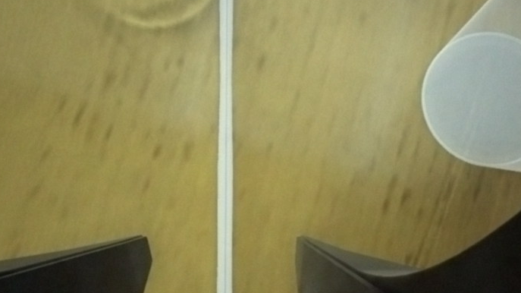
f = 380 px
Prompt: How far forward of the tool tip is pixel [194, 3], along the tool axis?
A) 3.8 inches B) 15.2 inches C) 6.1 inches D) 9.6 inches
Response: A

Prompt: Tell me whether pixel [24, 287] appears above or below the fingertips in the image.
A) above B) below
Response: B

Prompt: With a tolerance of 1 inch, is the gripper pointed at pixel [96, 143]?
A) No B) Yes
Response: A

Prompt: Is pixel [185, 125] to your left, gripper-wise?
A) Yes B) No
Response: A

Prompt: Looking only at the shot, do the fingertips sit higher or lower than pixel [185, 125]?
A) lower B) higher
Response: A

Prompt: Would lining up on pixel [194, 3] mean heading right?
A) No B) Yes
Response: A

